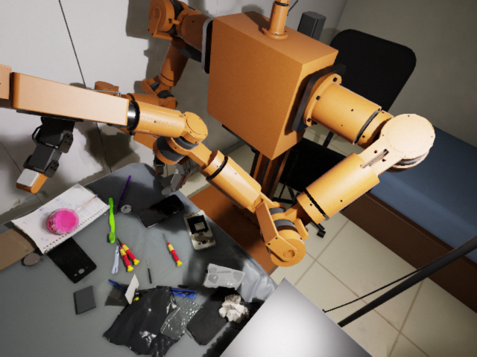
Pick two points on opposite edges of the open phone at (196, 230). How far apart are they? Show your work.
Real size ~ 7.2 cm
Opposite edges: (188, 233), (209, 226)
Size in the image = sqrt((209 - 188)**2 + (233 - 226)**2) = 22 px
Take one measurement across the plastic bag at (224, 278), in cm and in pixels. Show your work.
Real size ~ 10.8 cm
Opposite edges: (205, 274), (240, 283)
Size in the image = sqrt((240 - 205)**2 + (283 - 274)**2) = 36 px
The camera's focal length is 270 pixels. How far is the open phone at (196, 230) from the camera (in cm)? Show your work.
Depth = focal length * real size / size in the image = 270 * 7.2 / 22 = 88.4 cm
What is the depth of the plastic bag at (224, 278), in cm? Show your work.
Depth = focal length * real size / size in the image = 270 * 10.8 / 36 = 81.0 cm
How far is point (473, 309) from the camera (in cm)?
159.7
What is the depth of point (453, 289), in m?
1.629
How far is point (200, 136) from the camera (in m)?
0.515
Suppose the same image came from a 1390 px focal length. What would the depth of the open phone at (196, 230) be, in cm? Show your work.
Depth = focal length * real size / size in the image = 1390 * 7.2 / 22 = 454.9 cm
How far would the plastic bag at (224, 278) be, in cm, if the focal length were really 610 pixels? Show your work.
Depth = focal length * real size / size in the image = 610 * 10.8 / 36 = 183.0 cm
